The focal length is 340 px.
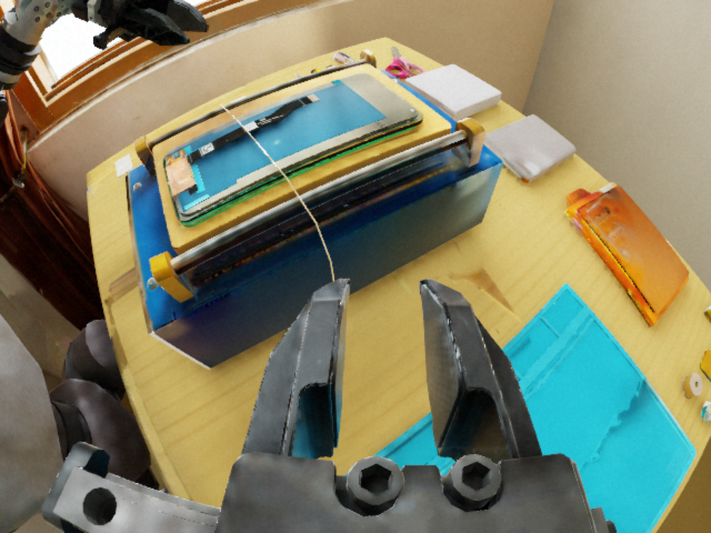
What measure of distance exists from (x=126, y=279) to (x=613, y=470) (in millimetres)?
467

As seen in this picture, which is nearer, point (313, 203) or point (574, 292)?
point (313, 203)

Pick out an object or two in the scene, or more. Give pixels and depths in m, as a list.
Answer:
- phone screen (296, 138): 0.197 m
- orange flat package (641, 255): 0.262 m

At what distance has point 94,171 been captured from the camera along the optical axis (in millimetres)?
375

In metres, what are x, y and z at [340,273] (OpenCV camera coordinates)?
(-0.010, 0.005, 0.228)

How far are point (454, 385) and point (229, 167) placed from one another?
177 millimetres

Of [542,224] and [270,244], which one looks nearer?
[270,244]

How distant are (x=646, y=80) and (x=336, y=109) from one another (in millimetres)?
1229

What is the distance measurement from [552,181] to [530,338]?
7.61 inches

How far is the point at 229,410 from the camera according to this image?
228 millimetres

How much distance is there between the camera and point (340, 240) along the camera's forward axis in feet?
0.65

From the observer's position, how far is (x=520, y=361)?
9.35 inches

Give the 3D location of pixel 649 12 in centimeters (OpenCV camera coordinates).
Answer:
(91.3, -78.9, 57.0)

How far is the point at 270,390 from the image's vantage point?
0.208ft

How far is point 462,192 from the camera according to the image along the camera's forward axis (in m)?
0.23

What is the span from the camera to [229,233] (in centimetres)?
17.1

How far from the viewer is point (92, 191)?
35.5 cm
